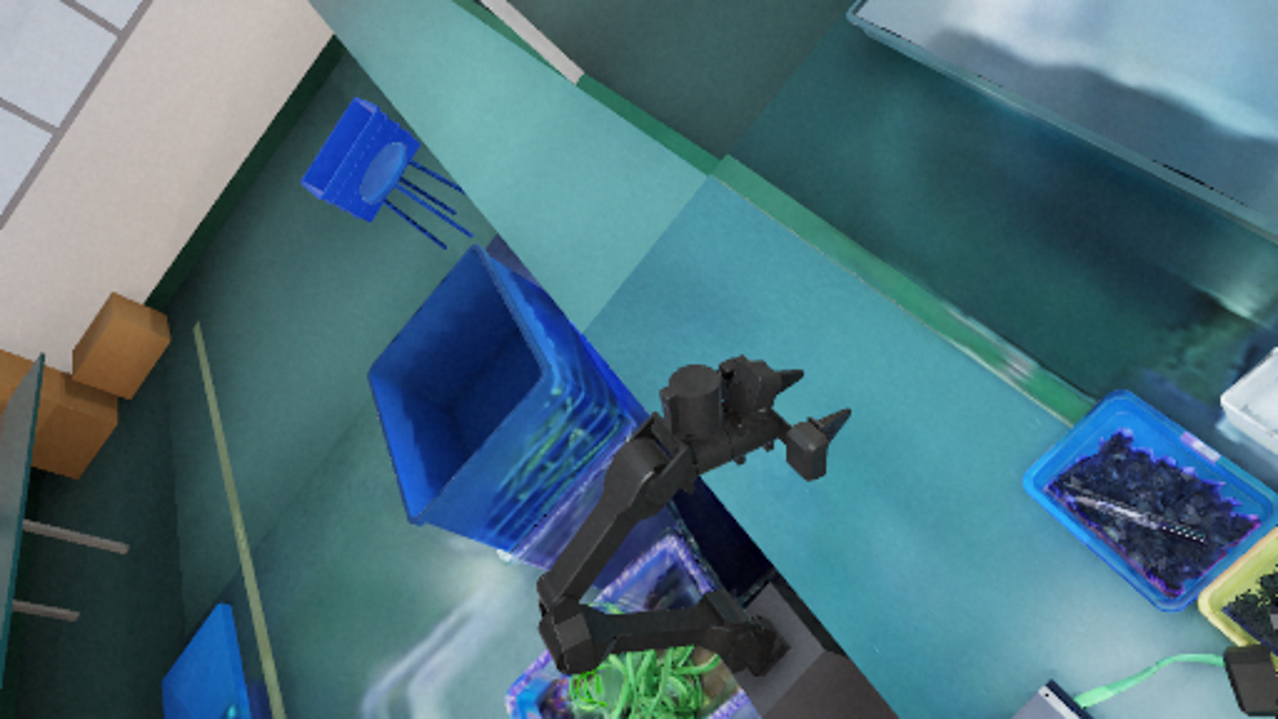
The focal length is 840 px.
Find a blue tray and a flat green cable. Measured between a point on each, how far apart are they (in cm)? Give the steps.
Blue tray: at (1201, 455), depth ~ 99.0 cm
Flat green cable: at (1129, 682), depth ~ 90.3 cm
Offset across the image ~ 27.0 cm
Depth offset = 99.0 - 90.3 = 8.7 cm
Straight-line distance = sqrt(offset across the image**2 + depth offset**2) = sqrt(27.0**2 + 8.7**2) = 28.4 cm
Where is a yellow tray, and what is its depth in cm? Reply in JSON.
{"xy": [1219, 590], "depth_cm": 92.7}
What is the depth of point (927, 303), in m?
1.338
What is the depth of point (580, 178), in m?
2.137
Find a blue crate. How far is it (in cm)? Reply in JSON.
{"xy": [512, 375], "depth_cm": 230.7}
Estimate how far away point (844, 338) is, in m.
1.412
